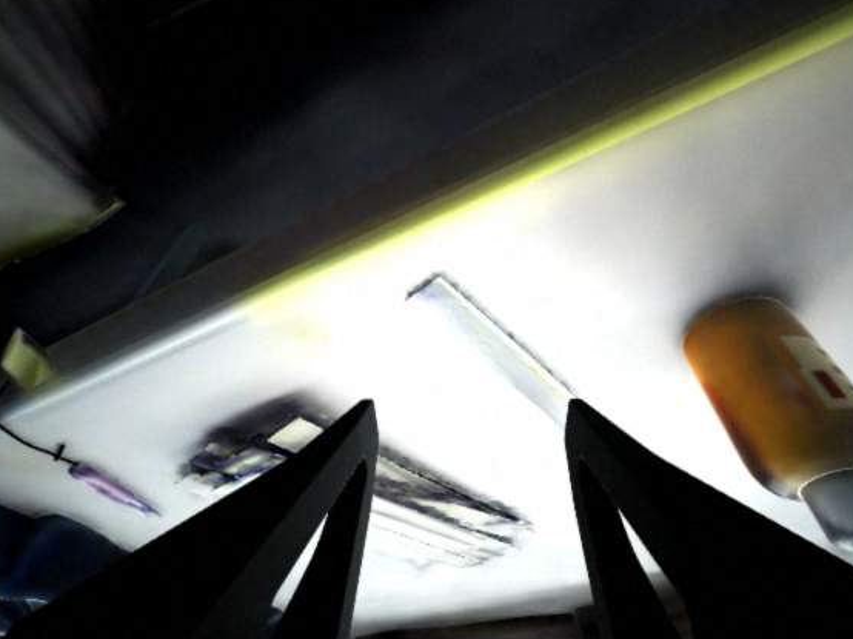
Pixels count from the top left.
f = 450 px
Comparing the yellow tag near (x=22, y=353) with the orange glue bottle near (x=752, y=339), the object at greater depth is the yellow tag.
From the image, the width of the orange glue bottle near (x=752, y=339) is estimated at 6.7 centimeters.
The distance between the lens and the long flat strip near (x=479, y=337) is 29.5 centimeters.
